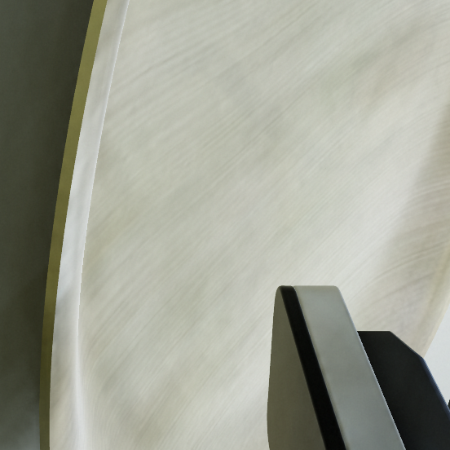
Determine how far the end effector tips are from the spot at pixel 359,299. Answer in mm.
About 177 mm
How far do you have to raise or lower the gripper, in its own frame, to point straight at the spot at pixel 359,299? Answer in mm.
Down by 88 mm
